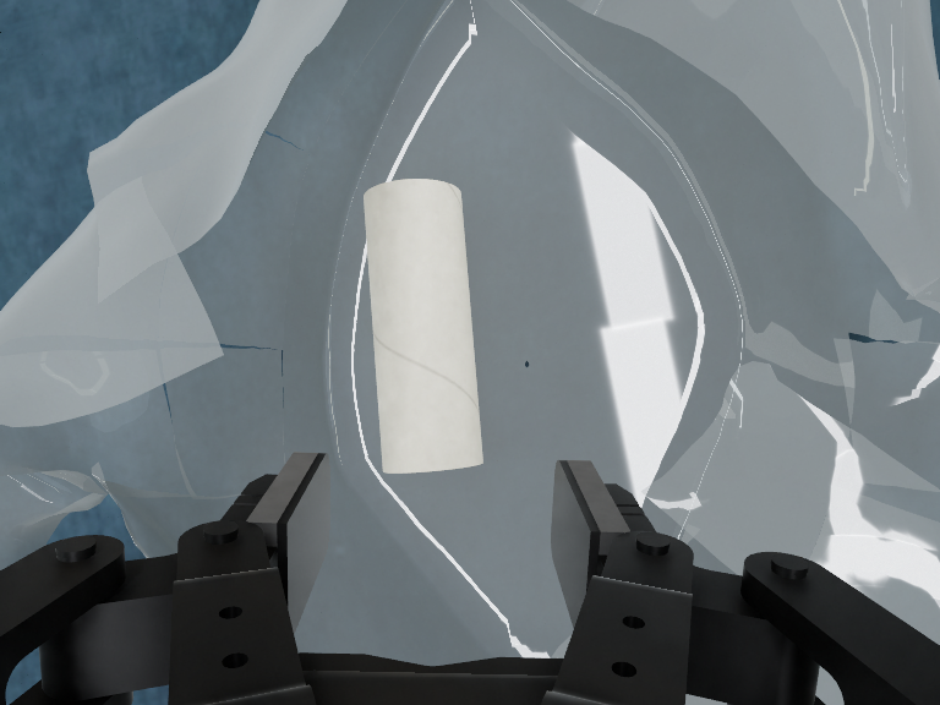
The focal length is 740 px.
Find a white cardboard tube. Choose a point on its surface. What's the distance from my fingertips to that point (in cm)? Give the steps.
Where the fingertips would meet: pixel (440, 508), depth ≈ 15.2 cm
White cardboard tube: pixel (402, 214), depth ≈ 27.3 cm
Ahead = object depth - fingertip depth = 27.3 - 15.2 = 12.1 cm
Right of the fingertips ≈ -1.9 cm
Down from the fingertips ≈ -8.3 cm
Total distance = √(ahead² + right² + down²) = √(12.1² + (-1.9)² + (-8.3)²) = 14.8 cm
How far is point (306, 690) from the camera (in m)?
0.065
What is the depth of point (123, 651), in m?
0.102
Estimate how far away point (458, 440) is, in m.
0.270
